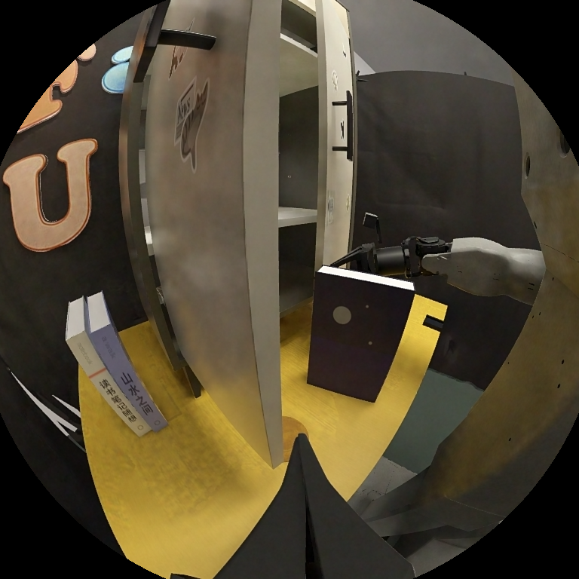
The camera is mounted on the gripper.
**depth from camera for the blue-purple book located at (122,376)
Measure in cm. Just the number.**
24

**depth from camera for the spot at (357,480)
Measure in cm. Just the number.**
25

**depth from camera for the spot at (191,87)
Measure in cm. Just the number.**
8

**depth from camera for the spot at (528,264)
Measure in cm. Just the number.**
20

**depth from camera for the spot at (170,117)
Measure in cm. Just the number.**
11

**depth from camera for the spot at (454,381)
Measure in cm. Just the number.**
120

